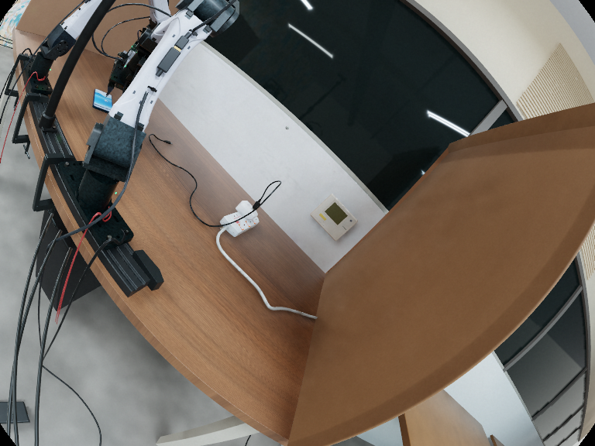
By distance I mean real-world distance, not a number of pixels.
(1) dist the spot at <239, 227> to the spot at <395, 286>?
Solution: 18.1 in
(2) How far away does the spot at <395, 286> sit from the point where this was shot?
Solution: 18.9 in
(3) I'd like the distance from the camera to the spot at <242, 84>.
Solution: 38.2 in
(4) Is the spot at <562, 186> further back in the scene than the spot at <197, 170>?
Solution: no
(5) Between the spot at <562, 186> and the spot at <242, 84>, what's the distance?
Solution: 44.9 in
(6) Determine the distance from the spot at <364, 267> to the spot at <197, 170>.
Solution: 25.8 in
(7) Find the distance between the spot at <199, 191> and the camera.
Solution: 28.7 in
